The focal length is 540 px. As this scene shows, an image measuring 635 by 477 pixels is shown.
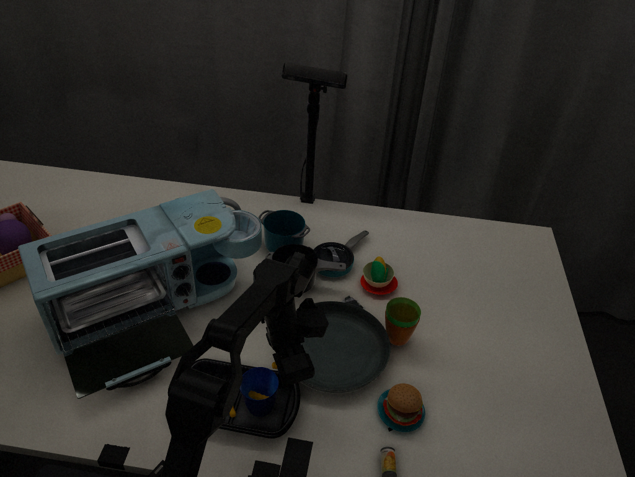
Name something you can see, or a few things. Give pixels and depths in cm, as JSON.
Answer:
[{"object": "blue cup", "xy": [263, 382], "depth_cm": 111.4}, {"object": "toy food", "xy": [379, 263], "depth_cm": 137.5}, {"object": "light blue toaster oven", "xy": [174, 245], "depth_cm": 118.1}, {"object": "green cup", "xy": [400, 314], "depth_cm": 126.6}, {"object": "toy hamburger", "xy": [397, 407], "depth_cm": 106.3}]

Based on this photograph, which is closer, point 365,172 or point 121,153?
point 365,172

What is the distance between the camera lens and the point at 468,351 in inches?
49.34

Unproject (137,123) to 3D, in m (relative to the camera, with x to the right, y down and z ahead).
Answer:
(-0.721, -0.460, 2.169)

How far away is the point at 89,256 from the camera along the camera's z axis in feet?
4.11

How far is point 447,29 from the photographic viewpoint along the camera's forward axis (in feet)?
5.52

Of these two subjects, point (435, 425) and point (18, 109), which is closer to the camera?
point (435, 425)

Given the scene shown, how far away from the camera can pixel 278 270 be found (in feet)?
2.92

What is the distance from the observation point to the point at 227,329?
740 mm

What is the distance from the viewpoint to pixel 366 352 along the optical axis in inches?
48.37

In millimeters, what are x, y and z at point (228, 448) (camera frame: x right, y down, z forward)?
(-172, 405, 1045)

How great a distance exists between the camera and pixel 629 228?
2053mm

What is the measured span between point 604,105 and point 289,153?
1.13 meters

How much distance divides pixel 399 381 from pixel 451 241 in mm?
522

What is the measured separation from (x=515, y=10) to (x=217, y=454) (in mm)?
1509

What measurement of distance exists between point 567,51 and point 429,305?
103.6cm

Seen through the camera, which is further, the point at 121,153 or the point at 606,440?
the point at 121,153

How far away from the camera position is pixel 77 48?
201.3 centimetres
